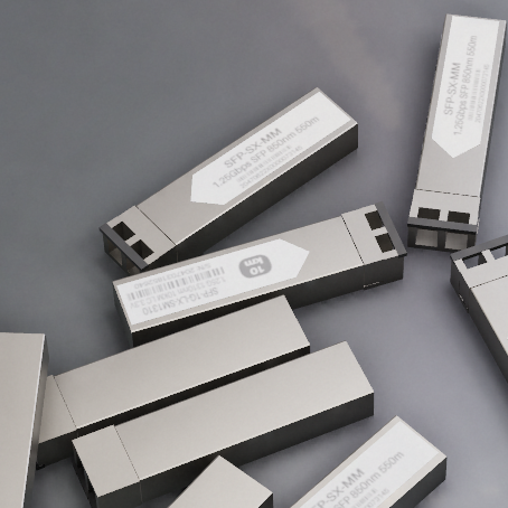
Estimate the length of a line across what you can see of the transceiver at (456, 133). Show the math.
Physical size ~ 1.4 cm
Opposite edges: (425, 129), (490, 138)
Apparent size = sqrt((490 - 425)**2 + (138 - 129)**2) = 66 px
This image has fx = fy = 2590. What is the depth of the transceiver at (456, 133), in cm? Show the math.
Depth = focal length * physical size / apparent size = 2590 * 1.4 / 66 = 54.9 cm
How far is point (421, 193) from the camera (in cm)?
52.3
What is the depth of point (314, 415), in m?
0.491
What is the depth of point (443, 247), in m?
0.523
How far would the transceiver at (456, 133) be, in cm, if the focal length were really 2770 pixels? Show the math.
Depth = focal length * physical size / apparent size = 2770 * 1.4 / 66 = 58.8 cm
